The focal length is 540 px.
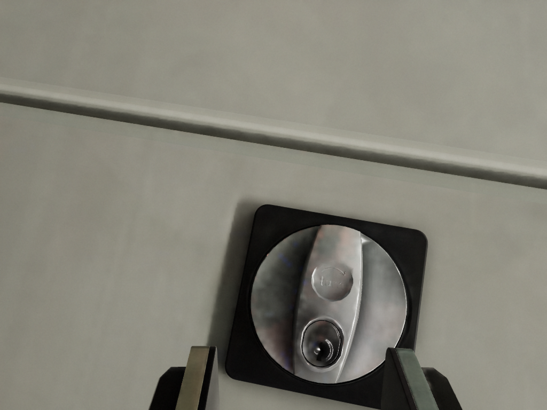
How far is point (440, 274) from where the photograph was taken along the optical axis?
264 millimetres

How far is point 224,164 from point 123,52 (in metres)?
0.090

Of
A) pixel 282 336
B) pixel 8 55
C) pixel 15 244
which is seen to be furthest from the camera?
pixel 8 55

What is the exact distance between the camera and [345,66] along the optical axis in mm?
295

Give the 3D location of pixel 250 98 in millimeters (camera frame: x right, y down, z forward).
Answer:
(-12, -58, 293)

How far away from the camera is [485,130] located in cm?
28.1

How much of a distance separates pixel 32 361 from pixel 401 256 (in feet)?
0.613

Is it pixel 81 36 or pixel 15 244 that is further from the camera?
pixel 81 36

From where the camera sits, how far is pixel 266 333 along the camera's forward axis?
10.14 inches

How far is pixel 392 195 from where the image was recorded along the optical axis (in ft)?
0.901

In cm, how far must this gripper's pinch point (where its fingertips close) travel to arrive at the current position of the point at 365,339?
11.6

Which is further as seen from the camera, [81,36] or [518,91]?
[81,36]

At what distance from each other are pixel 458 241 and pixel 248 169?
0.111 m

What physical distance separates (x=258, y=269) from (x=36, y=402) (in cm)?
12.3

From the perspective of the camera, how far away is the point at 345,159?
0.921 ft

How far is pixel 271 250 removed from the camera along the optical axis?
269mm

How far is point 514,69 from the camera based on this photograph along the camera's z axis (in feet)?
0.950

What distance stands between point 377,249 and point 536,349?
8.6 cm

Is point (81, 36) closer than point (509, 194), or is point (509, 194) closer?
point (509, 194)

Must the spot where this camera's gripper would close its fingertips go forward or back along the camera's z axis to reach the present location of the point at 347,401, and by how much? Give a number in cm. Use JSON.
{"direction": "forward", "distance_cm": 10.1}

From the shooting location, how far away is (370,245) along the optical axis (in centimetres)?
26.5

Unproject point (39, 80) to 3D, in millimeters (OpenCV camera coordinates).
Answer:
(-130, -69, 303)

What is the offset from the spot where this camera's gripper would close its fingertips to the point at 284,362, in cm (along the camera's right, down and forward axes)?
(-0.2, 2.8, 10.6)

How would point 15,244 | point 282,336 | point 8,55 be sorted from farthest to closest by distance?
point 8,55
point 15,244
point 282,336

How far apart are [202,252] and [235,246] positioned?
1.7 cm

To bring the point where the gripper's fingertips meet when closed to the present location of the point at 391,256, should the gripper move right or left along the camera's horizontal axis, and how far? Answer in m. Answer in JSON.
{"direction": "right", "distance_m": 0.050}

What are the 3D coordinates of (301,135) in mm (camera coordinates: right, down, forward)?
(15, -37, 287)
